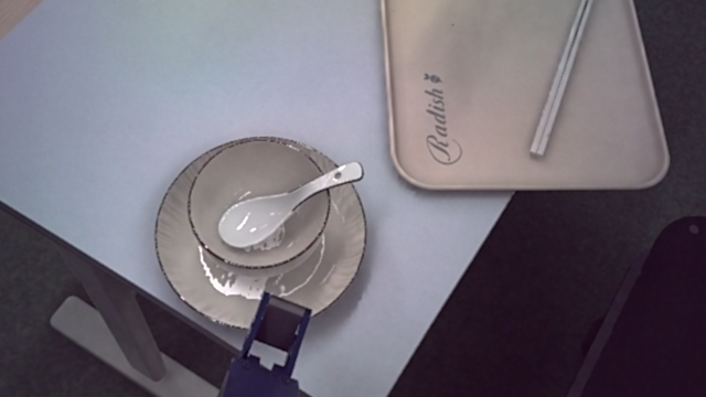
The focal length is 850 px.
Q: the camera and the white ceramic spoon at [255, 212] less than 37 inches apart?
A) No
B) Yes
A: B
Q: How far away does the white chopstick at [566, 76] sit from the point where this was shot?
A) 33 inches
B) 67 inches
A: A
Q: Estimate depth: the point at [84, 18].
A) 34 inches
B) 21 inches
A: A
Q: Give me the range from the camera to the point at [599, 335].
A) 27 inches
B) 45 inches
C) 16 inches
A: B
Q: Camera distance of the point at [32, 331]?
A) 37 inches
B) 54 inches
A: B
